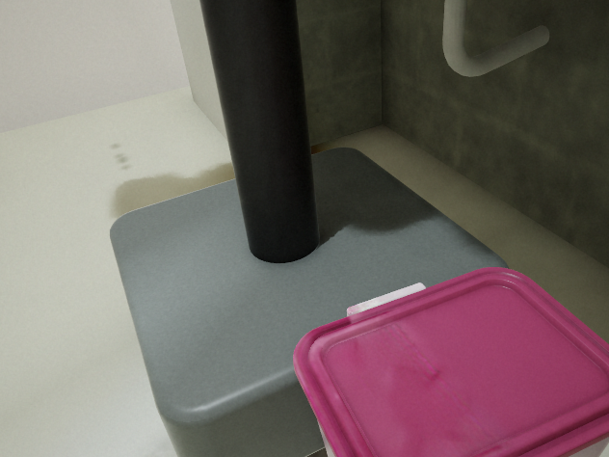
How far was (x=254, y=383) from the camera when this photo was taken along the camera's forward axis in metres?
0.692

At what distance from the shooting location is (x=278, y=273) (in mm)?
869

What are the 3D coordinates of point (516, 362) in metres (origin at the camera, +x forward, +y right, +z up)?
(0.583, 0.238, -0.151)

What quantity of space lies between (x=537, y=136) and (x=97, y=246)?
117.7 cm

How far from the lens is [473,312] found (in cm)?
65.0

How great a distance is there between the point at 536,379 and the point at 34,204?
158.1 centimetres

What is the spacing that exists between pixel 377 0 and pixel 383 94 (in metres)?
0.312

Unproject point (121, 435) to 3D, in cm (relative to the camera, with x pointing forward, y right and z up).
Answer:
(94.0, -33.2, -37.6)

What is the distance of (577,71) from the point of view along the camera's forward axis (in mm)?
1074

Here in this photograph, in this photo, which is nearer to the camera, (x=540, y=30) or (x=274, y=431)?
(x=274, y=431)

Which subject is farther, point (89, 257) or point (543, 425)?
point (89, 257)

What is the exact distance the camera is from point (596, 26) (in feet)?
3.290

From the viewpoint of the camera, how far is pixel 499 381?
1.855 feet

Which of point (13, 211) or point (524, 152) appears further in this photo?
point (13, 211)

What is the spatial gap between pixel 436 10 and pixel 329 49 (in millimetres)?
362

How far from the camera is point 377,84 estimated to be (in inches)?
70.17

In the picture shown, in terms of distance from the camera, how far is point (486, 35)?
1.275 m

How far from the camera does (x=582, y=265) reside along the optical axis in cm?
118.2

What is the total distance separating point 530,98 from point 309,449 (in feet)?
3.044

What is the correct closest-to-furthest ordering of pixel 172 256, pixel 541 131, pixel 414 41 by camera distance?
pixel 172 256
pixel 541 131
pixel 414 41

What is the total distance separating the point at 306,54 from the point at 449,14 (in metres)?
0.695

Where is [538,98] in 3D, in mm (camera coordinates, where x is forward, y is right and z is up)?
(1192, 539, 299)

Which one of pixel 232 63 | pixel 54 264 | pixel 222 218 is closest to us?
pixel 232 63
